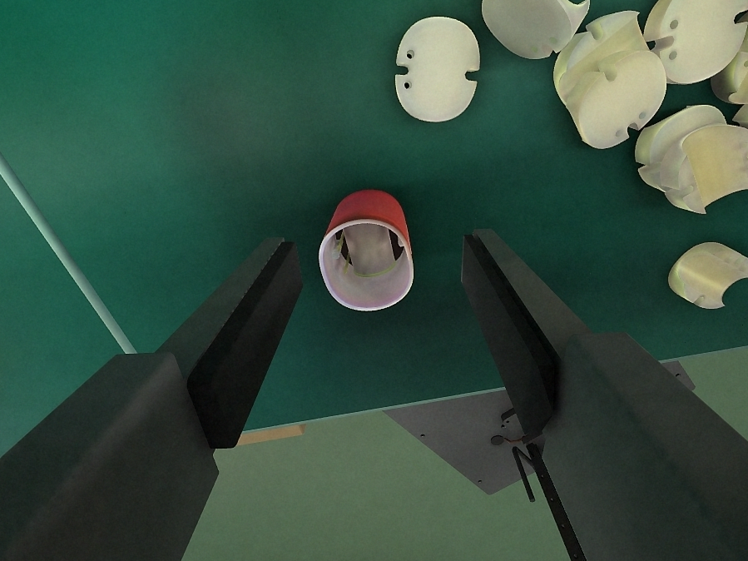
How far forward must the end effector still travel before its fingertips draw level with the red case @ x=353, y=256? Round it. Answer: 4 centimeters.
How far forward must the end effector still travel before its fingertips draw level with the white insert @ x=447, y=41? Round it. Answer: 4 centimeters.
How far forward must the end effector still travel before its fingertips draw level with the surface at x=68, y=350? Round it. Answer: 5 centimeters.
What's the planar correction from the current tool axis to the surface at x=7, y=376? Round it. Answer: Left 18 centimeters / down 8 centimeters.
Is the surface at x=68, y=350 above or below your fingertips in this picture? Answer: Below.
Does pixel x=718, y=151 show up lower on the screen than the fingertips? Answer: No.
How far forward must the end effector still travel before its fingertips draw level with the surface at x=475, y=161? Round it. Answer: 5 centimeters.
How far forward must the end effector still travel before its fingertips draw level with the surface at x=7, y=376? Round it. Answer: 5 centimeters.
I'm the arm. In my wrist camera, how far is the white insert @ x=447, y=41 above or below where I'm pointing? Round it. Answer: Up 5 centimeters.
